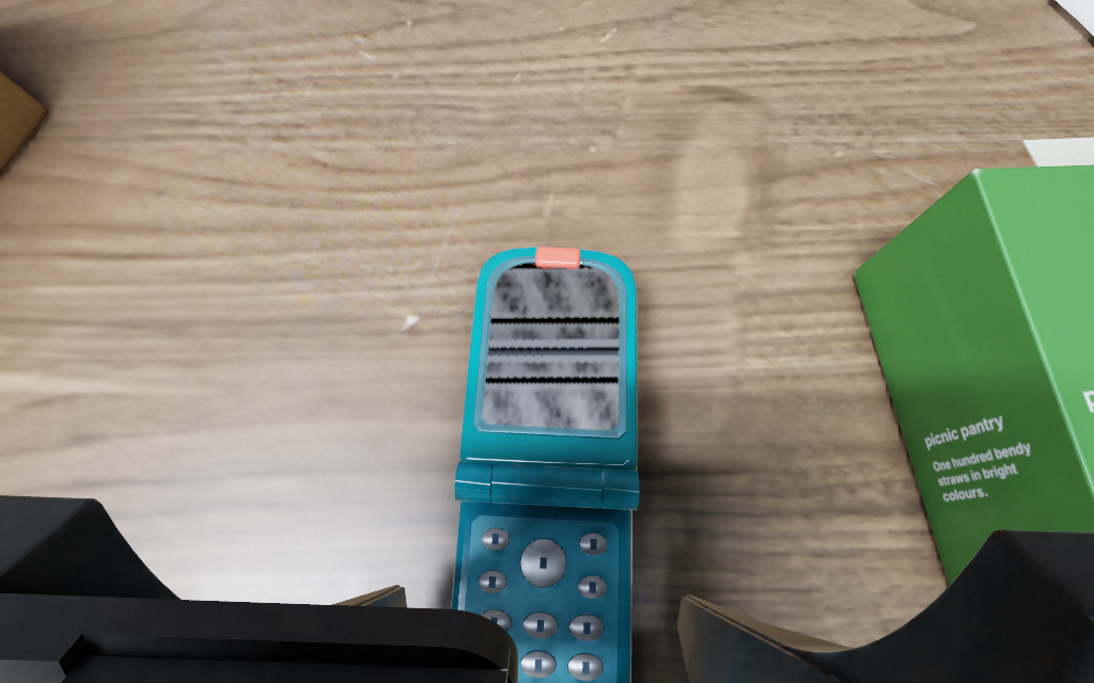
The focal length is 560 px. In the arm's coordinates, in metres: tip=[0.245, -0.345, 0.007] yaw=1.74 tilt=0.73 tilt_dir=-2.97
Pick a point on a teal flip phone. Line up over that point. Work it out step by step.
Teal flip phone: pixel (538, 482)
Going straight down, the gripper lands at: (543, 595)
Error right in the image ≈ -0.002 m
Error up in the image ≈ 0.032 m
Image right, in the arm's axes = (cos(yaw), sin(yaw)) = (cos(1.74), sin(1.74)) = (-0.168, 0.986)
Image up, in the arm's axes = (-sin(yaw), cos(yaw)) = (-0.986, -0.168)
Move = error right * image right + error up * image up = -0.002 * (-0.168, 0.986) + 0.032 * (-0.986, -0.168) = (-0.031, -0.007) m
New position = tip + move = (0.245, -0.345) + (-0.031, -0.007) = (0.214, -0.352) m
Distance to move = sqrt((-0.031)^2 + (-0.007)^2) = 0.032 m
Lined up already (within 0.02 m)? 0.032 >= 0.02, so no
